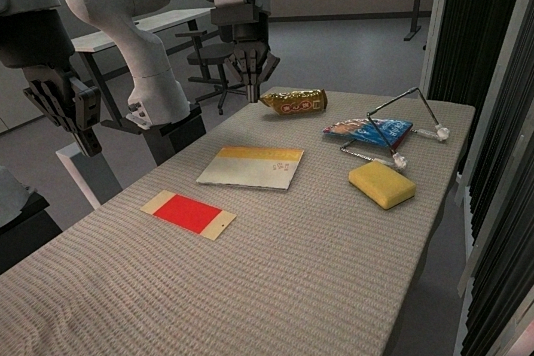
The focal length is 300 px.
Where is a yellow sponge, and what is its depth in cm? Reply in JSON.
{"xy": [397, 189], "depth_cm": 52.4}
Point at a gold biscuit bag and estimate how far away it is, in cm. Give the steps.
Location: (281, 105)
Opposite edges: (266, 105), (327, 100)
Span in pixels = √((327 - 266)² + (105 - 100)²) = 61 px
Actual span ≈ 18.2 cm
Depth = focal length · actual span / span in pixels = 300 · 18.2 / 61 = 89.5 cm
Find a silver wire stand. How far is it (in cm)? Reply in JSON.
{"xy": [440, 134], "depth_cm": 65.9}
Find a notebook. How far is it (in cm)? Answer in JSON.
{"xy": [268, 173], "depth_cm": 64.5}
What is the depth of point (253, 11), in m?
0.540
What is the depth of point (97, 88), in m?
0.355
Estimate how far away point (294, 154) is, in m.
0.696
